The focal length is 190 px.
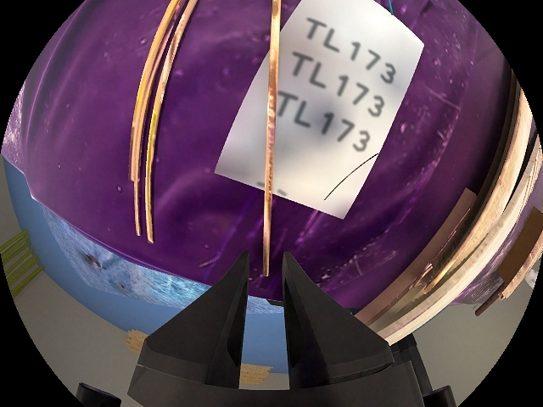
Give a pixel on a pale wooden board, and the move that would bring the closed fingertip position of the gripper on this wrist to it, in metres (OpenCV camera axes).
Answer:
[416,315], offset (0.120, 0.058, -0.004)

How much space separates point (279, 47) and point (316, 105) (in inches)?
1.25

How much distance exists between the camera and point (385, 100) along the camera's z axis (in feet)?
0.238

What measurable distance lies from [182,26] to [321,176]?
10.3cm

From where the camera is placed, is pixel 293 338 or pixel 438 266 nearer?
pixel 293 338

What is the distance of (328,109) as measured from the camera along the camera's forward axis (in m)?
0.076

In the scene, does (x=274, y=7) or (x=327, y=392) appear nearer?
(x=327, y=392)

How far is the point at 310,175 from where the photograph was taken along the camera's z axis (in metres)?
0.092

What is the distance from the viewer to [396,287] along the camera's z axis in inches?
5.35

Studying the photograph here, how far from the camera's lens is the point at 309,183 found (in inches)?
3.70

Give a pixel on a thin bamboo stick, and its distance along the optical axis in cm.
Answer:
(274, 34), 5.8 cm

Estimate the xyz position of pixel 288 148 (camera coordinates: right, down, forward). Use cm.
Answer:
(0.8, -2.5, 8.6)

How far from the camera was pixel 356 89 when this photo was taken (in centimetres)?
7.1

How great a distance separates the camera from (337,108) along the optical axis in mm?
76

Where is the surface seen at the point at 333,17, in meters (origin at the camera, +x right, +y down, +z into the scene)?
(0.029, -0.085, 0.054)

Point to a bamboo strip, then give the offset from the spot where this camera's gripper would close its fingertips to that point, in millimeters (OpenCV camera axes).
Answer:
(475, 228), offset (132, -16, -37)

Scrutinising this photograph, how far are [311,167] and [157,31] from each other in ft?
0.348

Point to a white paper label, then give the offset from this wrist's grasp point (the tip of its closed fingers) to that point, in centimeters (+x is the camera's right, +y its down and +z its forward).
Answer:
[331,41], offset (3.0, -10.5, -4.6)

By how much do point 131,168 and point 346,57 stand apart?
124 mm

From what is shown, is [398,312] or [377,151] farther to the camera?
[398,312]

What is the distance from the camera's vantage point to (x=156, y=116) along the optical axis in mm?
74
